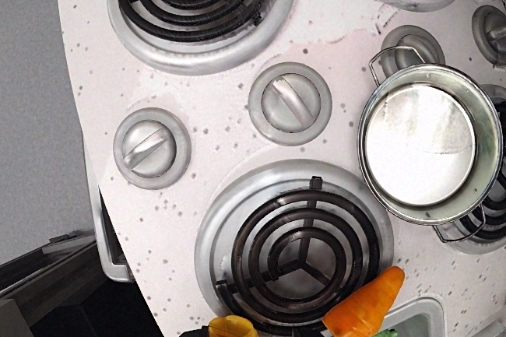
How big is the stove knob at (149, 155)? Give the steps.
Physical size ~ 3.6 cm
Edges: (149, 120), (149, 177)
Size in the image = 177 - 120 = 57 px
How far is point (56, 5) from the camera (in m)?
0.773
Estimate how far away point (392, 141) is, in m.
0.193
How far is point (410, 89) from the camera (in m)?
0.192
